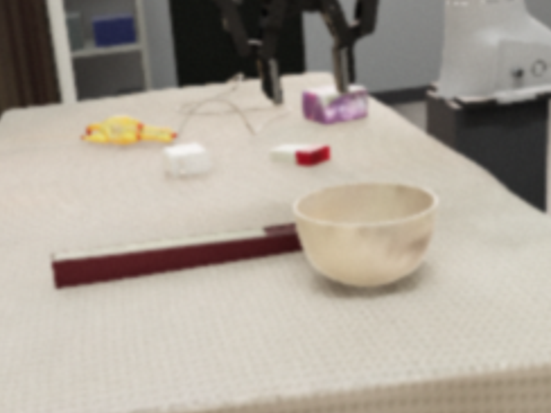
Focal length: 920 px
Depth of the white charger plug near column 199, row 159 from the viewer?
113.1 centimetres.
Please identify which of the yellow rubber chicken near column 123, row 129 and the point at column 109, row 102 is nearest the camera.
The yellow rubber chicken near column 123, row 129.
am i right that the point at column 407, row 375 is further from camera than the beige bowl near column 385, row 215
No.
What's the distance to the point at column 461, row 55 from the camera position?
140.2 centimetres.
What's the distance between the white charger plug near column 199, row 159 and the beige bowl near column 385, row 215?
37.2 centimetres.
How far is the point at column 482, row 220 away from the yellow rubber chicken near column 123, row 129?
59.7 centimetres.
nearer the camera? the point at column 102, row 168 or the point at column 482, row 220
The point at column 482, row 220.
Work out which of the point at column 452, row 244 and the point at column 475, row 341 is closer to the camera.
The point at column 475, row 341.
